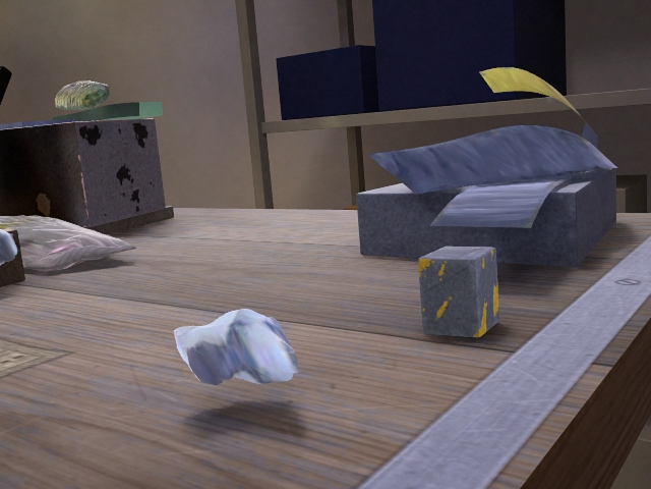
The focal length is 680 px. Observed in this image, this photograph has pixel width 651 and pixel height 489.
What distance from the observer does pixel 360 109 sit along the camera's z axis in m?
1.452

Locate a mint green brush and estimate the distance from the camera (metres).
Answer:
[96,95], 0.482 metres

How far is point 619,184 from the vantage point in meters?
1.289

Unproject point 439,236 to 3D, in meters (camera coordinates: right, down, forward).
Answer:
(0.047, -0.003, 0.278)

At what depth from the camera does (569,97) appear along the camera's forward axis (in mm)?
1153

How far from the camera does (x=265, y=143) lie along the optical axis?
157.7 centimetres

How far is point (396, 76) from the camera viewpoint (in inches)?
53.77

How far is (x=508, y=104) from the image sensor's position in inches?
47.91

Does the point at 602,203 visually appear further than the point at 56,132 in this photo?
No

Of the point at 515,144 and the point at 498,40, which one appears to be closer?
the point at 515,144

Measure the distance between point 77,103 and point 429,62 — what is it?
94.6 cm

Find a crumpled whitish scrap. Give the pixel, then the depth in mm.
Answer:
[219, 352], 140 mm

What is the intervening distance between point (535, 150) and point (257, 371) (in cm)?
17.8

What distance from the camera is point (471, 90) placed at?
1.282 m

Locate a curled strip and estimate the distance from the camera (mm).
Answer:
[551, 147], 277 mm

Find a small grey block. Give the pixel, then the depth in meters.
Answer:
(446, 286), 0.181 meters

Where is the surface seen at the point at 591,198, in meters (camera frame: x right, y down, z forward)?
(0.105, -0.018, 0.269)

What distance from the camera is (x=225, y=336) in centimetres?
14.1

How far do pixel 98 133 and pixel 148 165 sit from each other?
5.0cm

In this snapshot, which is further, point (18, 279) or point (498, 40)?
point (498, 40)

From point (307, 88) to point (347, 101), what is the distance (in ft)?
0.362
